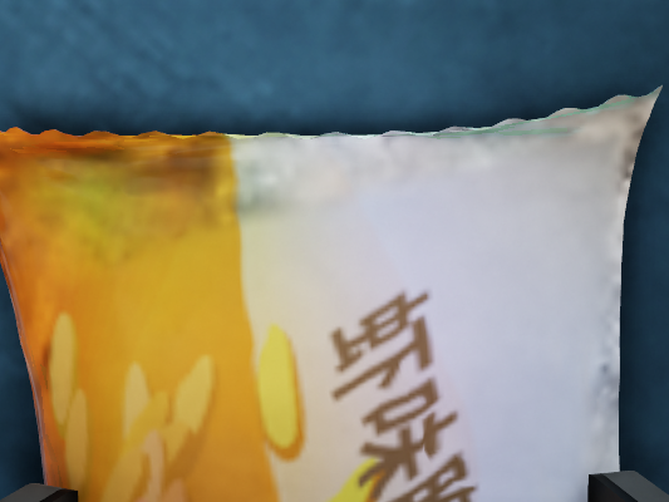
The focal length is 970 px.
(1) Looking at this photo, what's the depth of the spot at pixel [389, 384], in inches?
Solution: about 4.9 in
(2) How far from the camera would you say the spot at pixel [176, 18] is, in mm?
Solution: about 139 mm
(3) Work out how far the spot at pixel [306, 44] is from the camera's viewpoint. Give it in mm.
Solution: about 139 mm
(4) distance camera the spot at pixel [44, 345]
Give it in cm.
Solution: about 13.2 cm
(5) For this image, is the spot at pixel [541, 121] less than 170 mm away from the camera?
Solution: yep
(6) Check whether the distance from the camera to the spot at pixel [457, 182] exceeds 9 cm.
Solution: yep
